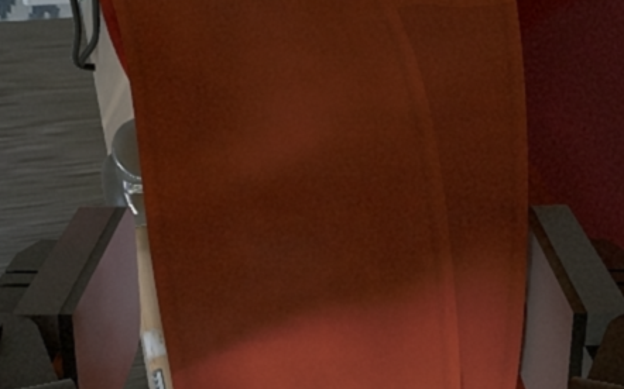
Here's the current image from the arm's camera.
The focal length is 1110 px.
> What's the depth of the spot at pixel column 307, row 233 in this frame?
Around 14.3 centimetres.
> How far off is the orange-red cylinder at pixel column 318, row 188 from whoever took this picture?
Its depth is about 14.3 centimetres.
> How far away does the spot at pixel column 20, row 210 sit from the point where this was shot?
Looks like 206.4 centimetres.
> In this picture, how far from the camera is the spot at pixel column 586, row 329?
Looks like 12.1 centimetres.
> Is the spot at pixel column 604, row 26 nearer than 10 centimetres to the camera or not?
no
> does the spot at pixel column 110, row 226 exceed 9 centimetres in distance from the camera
yes
